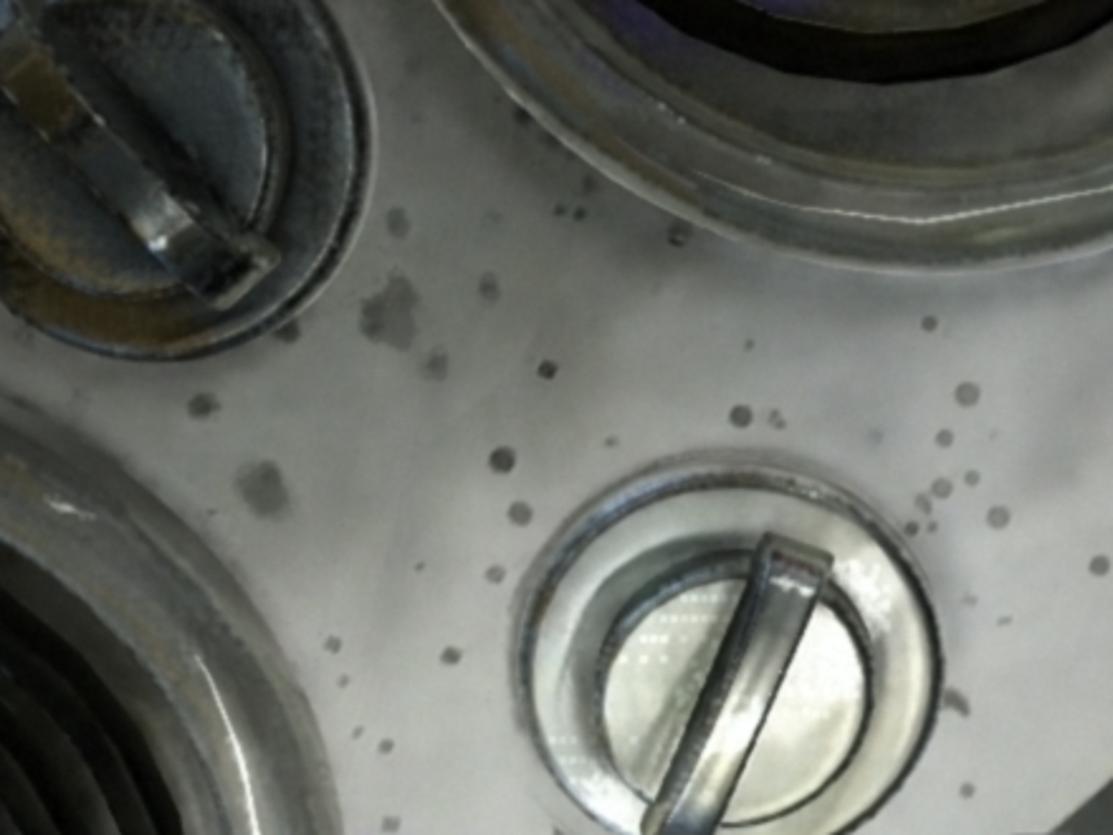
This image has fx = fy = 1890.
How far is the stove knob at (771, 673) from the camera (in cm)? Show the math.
True size ≈ 3.5 cm
Edges: (604, 751), (867, 629)
Size in pixels = √((867 - 604)² + (751 - 629)²) = 290 px
Depth = focal length × true size / size in pixels = 1890 × 3.5 / 290 = 22.8 cm
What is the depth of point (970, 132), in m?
0.214
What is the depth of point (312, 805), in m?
0.236
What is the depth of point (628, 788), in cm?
23.2
